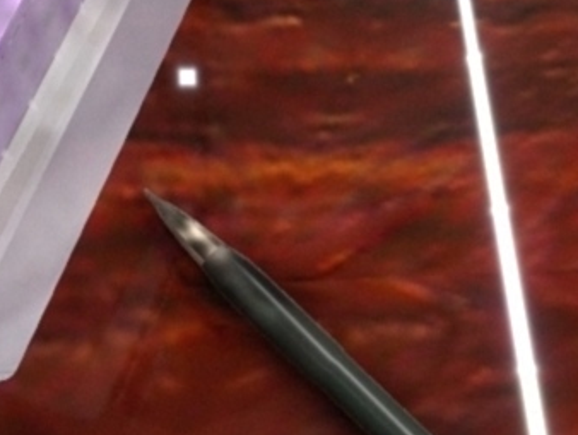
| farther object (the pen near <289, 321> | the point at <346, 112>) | point at <346, 112> |
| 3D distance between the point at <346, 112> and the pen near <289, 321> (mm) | 58 |
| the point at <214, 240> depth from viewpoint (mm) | 144 |
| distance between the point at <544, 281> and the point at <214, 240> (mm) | 81 |
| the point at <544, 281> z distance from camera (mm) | 158 |
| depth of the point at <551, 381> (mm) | 150 |
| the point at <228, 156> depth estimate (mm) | 159 |
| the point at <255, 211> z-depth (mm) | 155 |
